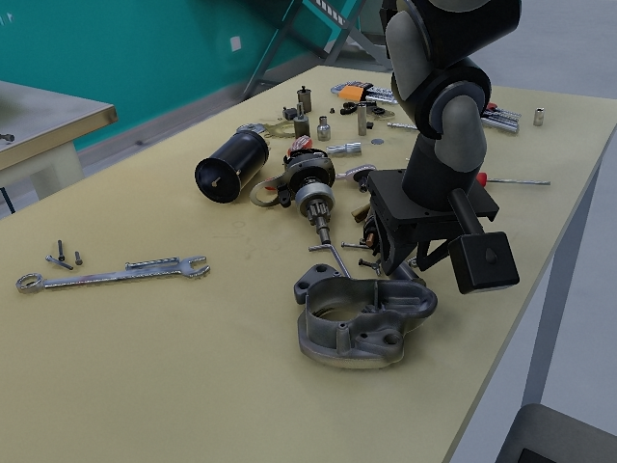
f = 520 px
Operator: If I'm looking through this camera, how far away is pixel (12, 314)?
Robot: 21.3 inches
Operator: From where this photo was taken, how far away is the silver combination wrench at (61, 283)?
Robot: 22.5 inches
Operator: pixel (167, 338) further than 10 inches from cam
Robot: yes
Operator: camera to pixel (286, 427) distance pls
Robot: 15.8 inches
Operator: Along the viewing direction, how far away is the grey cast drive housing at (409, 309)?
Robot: 18.7 inches
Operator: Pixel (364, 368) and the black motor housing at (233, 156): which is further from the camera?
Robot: the black motor housing at (233, 156)
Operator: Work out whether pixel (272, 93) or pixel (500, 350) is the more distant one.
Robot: pixel (272, 93)
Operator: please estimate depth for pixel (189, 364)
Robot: 18.3 inches
